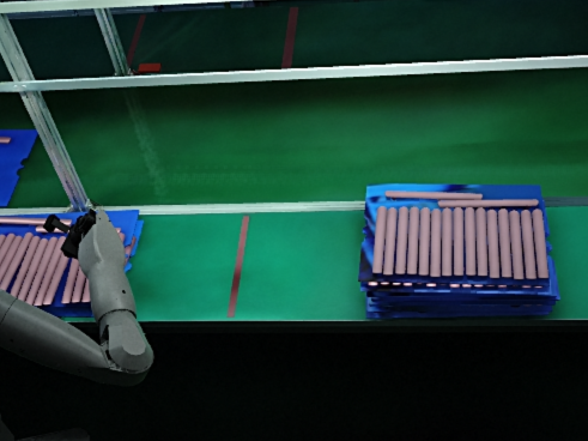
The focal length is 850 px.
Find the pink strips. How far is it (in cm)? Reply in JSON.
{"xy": [474, 222], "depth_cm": 232.0}
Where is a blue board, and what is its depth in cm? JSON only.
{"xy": [374, 195], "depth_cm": 243.8}
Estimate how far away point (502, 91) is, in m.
2.866
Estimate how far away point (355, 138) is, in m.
2.797
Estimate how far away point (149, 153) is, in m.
2.854
